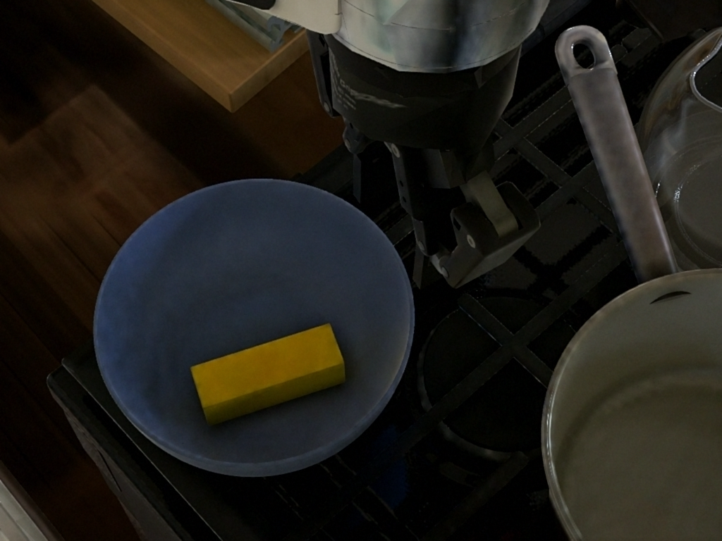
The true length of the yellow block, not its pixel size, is 8.1 cm.
